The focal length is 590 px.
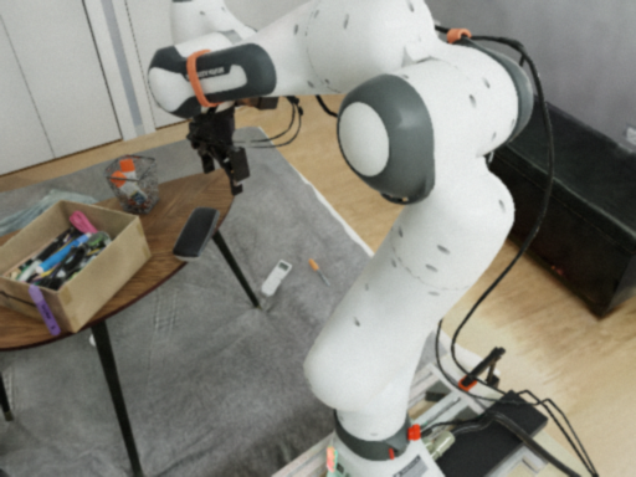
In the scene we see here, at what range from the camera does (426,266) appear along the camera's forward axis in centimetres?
60.5

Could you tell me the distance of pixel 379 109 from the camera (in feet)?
1.667

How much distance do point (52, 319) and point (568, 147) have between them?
6.815 feet

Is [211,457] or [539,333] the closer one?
[211,457]

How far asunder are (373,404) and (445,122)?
46.5cm

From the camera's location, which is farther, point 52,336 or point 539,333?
point 539,333

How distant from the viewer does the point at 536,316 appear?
2283mm

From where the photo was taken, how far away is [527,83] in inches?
23.35

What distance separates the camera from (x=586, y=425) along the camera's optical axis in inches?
76.08

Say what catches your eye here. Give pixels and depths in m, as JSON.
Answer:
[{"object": "mesh basket", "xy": [149, 208], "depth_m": 1.363}, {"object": "brown cardboard box", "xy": [71, 317], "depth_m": 1.064}, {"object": "purple marker", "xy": [52, 326], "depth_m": 1.067}]

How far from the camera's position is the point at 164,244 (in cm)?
127.3

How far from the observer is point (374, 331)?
692 millimetres

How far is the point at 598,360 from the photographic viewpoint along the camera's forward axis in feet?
6.958

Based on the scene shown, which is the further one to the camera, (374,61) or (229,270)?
(229,270)

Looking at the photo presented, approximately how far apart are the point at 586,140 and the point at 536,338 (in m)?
0.862

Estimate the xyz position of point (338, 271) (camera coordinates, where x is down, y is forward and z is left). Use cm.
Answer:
(10.5, 188.1, -6.6)

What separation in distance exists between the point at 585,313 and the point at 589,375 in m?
0.297

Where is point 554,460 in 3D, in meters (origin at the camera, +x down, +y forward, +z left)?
(0.383, 1.017, -0.409)
